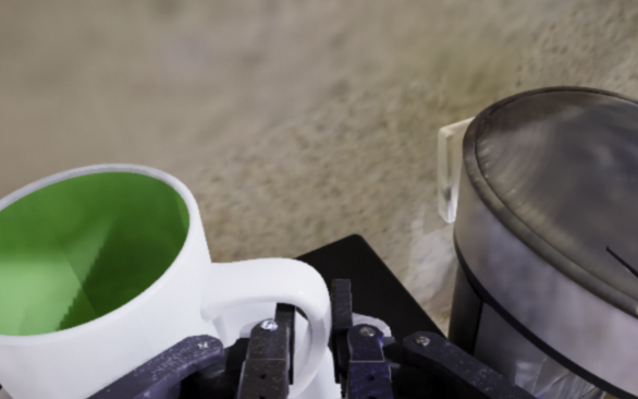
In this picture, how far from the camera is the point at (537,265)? 27.8 cm
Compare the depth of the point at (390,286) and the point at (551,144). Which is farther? the point at (390,286)
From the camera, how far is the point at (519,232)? 27.9 cm
